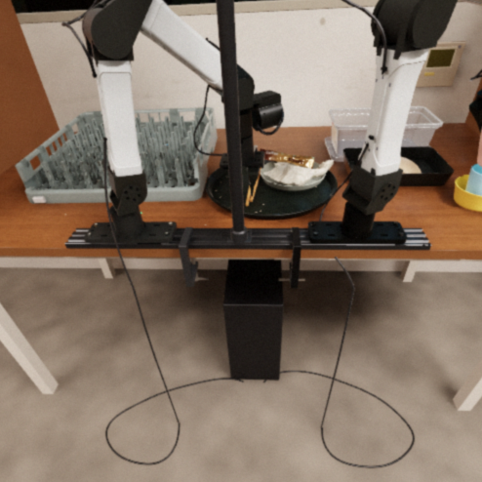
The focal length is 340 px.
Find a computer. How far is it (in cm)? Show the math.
Position in the image: (261, 322)
Opposite edges: (224, 320), (282, 320)
Size in the image = 282 - 224 = 58 px
Physical size ≈ 18.8 cm
Depth = focal length · physical size / size in the image = 340 · 18.8 / 58 = 110.2 cm
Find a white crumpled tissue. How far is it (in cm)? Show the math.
Position in the image: (285, 173)
Opposite edges: (264, 175), (325, 172)
Size in the image = √((325 - 264)² + (175 - 172)²) = 61 px
Physical size ≈ 17.1 cm
Depth = focal length · physical size / size in the image = 340 · 17.1 / 61 = 95.3 cm
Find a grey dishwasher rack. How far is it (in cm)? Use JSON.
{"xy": [63, 179], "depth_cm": 103.3}
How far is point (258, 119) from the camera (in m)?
0.751
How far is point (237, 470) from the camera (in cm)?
109.8
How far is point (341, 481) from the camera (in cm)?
106.2
